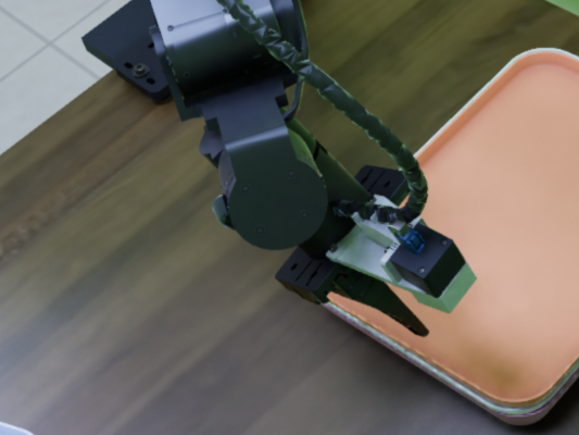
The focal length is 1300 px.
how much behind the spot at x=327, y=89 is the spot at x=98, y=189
roughly 50 cm
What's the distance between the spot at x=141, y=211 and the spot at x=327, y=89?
roughly 50 cm
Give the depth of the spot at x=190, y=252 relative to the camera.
roughly 109 cm
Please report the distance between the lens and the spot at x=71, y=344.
roughly 105 cm
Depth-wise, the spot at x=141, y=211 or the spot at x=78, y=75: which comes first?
the spot at x=141, y=211
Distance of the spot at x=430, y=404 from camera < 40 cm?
no
